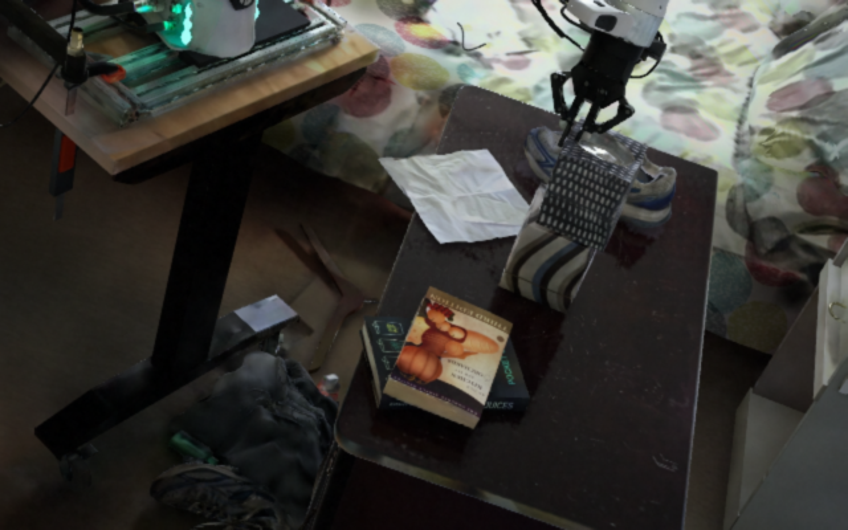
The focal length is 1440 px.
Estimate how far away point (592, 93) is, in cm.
205.6
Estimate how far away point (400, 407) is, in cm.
195.7
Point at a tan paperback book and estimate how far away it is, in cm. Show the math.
Pixel: (429, 365)
Opposite edges: (405, 339), (493, 376)
Apparent size = √((493 - 405)² + (376 - 339)²) = 95 px
Actual size ≈ 13.1 cm
Distance = focal length · actual size / apparent size = 1440 · 13.1 / 95 = 198.6 cm
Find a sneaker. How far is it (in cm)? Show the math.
Pixel: (236, 494)
Opposite edges: (151, 496), (275, 496)
Apparent size = 275 - 151 = 124 px
Actual size ≈ 22.8 cm
Distance = focal length · actual size / apparent size = 1440 · 22.8 / 124 = 264.8 cm
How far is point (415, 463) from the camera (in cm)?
189.9
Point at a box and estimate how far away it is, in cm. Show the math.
Pixel: (582, 200)
Opposite edges: (553, 167), (626, 198)
Apparent size = √((626 - 553)² + (198 - 167)²) = 79 px
Actual size ≈ 11.4 cm
Distance = focal length · actual size / apparent size = 1440 · 11.4 / 79 = 207.8 cm
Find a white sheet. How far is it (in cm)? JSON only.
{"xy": [455, 203], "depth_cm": 232.3}
